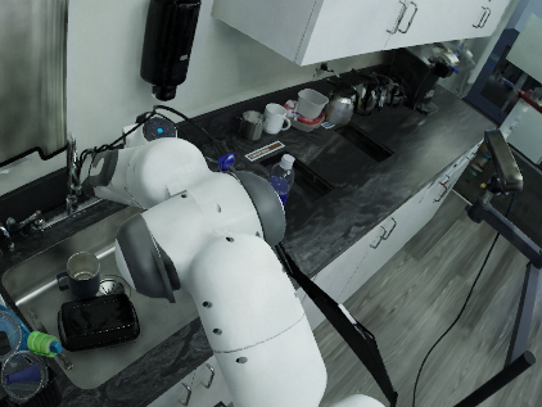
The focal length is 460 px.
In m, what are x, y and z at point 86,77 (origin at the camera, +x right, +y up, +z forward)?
(-0.440, 0.316, 1.027)

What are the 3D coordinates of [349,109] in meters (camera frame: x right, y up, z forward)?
(0.316, 0.384, 1.818)

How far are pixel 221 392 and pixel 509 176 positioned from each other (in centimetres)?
113.7

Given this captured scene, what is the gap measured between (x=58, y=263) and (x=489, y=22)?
7.323 feet

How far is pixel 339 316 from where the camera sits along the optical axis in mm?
620

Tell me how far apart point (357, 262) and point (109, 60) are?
1.162 meters

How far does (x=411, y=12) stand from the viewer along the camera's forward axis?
1.341 m

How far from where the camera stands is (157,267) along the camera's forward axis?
48.5 centimetres

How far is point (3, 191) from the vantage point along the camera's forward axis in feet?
3.325

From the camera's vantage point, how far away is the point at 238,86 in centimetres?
153.2

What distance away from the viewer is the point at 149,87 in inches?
48.02

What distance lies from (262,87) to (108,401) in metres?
1.199

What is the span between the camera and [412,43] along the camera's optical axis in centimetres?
151.3

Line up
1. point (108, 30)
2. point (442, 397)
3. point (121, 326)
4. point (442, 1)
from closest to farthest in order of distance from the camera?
point (108, 30) < point (121, 326) < point (442, 1) < point (442, 397)

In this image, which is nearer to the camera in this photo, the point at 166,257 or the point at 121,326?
the point at 166,257

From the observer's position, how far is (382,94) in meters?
2.017

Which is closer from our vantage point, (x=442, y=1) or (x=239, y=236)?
(x=239, y=236)
